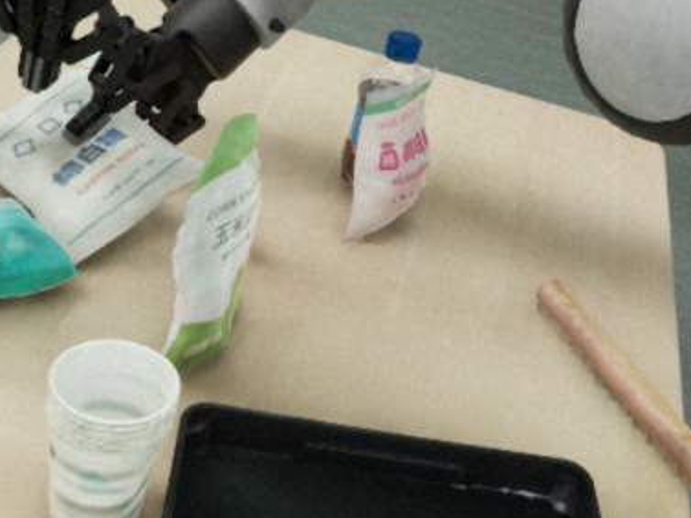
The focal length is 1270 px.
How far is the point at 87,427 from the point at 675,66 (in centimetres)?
39.1

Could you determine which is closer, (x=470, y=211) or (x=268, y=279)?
(x=268, y=279)

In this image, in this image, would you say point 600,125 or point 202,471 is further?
point 600,125

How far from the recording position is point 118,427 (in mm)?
715

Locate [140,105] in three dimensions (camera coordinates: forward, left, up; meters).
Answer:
(1.080, 0.174, 0.131)

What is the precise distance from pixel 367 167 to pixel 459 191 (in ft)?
0.607

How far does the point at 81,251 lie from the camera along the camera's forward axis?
0.981m

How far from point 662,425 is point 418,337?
0.654ft

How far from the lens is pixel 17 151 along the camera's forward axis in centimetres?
104.2

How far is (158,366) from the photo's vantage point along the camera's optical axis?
0.766 meters

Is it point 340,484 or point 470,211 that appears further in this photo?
point 470,211

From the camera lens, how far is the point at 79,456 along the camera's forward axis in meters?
0.729

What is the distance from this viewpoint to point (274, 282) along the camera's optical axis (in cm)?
103.1

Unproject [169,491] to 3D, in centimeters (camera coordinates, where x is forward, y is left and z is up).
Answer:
(76.7, 10.3, -13.6)

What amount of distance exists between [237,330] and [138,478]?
0.232 metres

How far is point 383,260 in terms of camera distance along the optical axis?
3.586 feet

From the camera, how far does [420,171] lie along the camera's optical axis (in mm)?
1097
